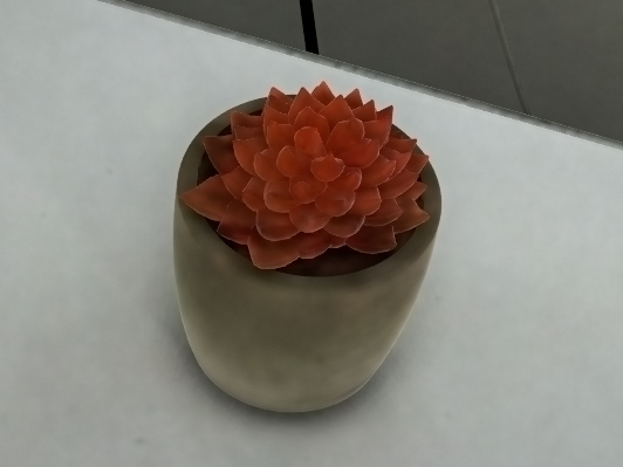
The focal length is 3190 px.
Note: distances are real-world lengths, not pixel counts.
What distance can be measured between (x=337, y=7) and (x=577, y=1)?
0.11 meters

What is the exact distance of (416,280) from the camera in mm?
732

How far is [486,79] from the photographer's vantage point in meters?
1.38

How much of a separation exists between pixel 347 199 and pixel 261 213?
2.0 cm

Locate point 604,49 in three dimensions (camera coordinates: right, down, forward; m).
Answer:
(0.124, -0.078, 1.349)

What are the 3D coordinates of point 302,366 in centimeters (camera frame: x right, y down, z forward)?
(-0.2, 3.1, 73.5)

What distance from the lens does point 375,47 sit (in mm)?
1388

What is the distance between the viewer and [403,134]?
74.7 centimetres

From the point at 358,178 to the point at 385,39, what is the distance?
671 millimetres

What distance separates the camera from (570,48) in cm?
135.4

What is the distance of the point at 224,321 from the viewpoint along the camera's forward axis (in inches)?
28.75

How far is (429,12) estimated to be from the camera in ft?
4.47

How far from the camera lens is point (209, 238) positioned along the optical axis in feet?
2.37
